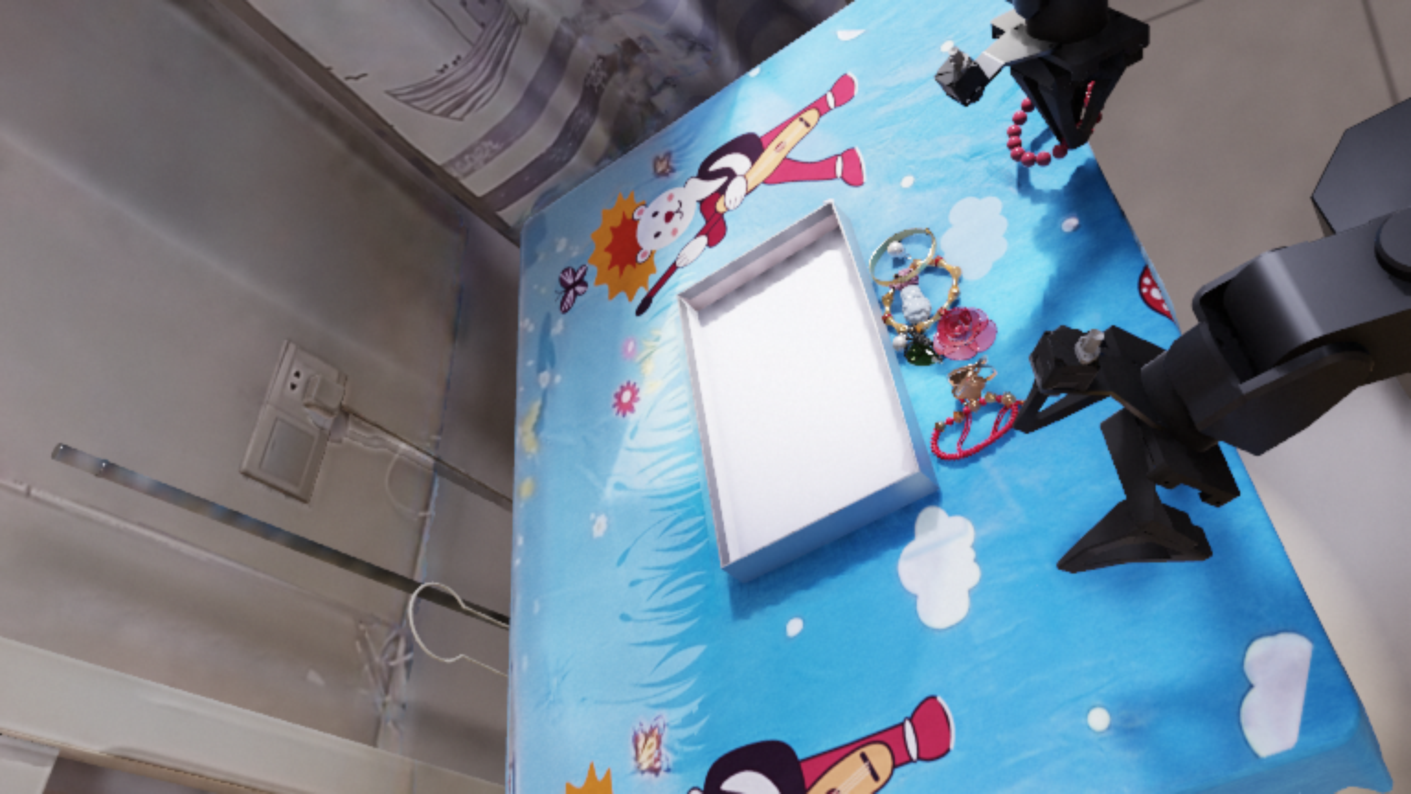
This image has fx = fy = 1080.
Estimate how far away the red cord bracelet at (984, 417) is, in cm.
79.9
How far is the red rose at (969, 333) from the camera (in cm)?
81.9
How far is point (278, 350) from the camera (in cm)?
132.4
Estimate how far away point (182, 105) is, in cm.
129.3
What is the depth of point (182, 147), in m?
1.28
